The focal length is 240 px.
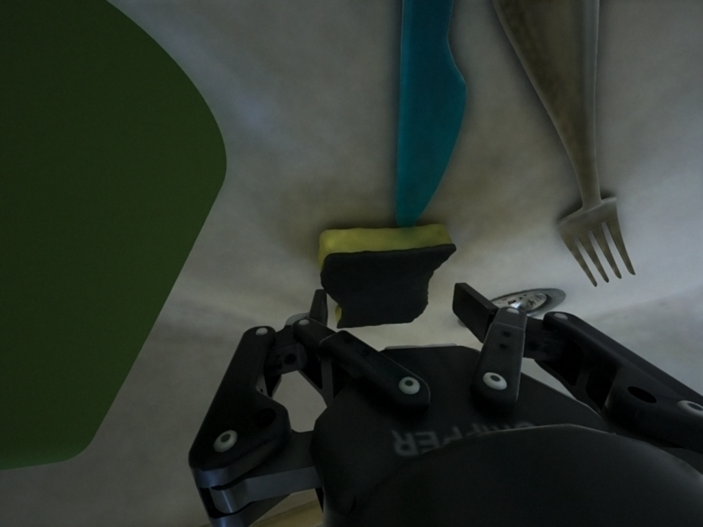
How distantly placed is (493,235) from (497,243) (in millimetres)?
12

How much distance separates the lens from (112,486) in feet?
0.493

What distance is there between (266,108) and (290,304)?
15.3cm

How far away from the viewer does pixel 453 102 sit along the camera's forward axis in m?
0.079

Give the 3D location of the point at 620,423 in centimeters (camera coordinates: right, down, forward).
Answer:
(7.9, 4.7, 7.0)

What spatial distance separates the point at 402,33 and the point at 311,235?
0.091 m

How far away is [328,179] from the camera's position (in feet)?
0.341

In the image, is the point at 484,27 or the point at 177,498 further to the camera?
the point at 177,498

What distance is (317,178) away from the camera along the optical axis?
0.103 meters

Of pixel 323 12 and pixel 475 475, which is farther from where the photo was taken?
pixel 323 12

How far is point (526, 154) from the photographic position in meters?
0.103

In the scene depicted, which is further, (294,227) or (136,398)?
(136,398)

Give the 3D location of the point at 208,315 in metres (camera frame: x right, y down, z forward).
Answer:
(-0.118, 0.043, 0.196)

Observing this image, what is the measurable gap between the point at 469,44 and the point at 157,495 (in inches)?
11.76

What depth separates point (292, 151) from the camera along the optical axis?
9.2 centimetres

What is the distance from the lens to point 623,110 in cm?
9.1

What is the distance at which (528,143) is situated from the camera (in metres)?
0.098
